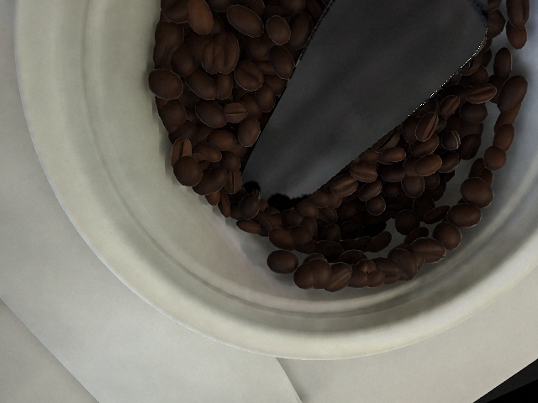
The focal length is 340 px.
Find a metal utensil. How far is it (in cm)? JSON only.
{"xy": [368, 74], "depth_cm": 10.5}
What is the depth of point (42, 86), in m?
0.073
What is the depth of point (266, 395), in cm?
16.8
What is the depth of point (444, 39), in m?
0.101
